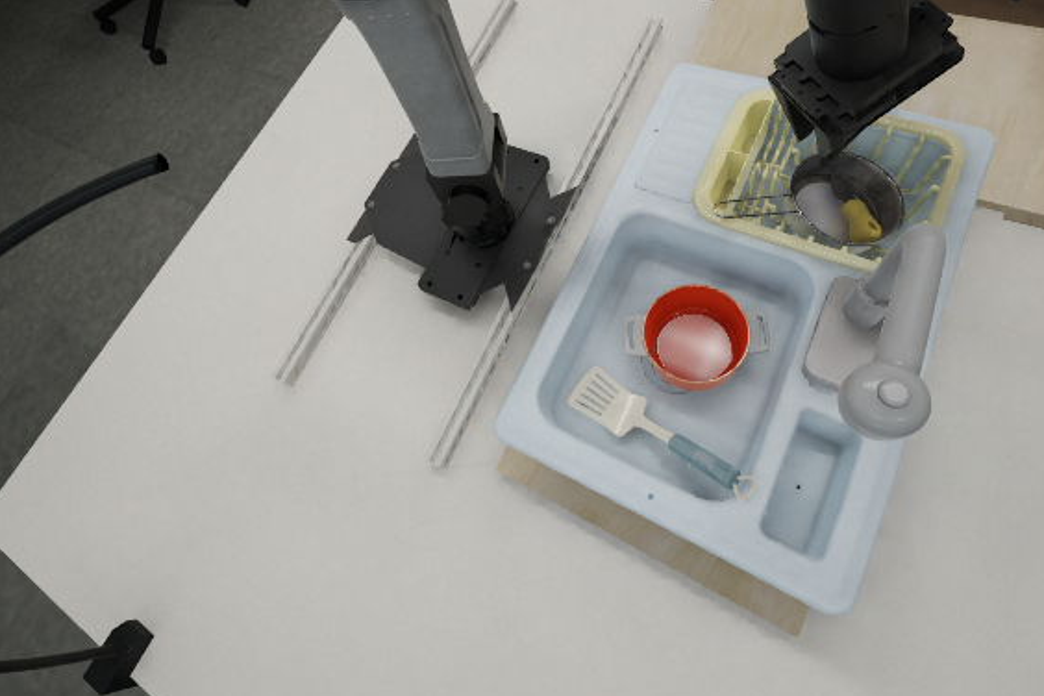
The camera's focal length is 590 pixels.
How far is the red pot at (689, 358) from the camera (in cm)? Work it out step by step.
Actual size ≈ 9.0 cm
Edges: (668, 290), (727, 381)
Apparent size = √((727 − 668)² + (381 − 290)²) = 108 px
Depth = focal length × actual size ÷ apparent size = 590 × 9.0 ÷ 108 = 49.2 cm
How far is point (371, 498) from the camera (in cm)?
59.1
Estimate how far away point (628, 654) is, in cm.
49.0
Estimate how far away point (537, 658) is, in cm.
50.4
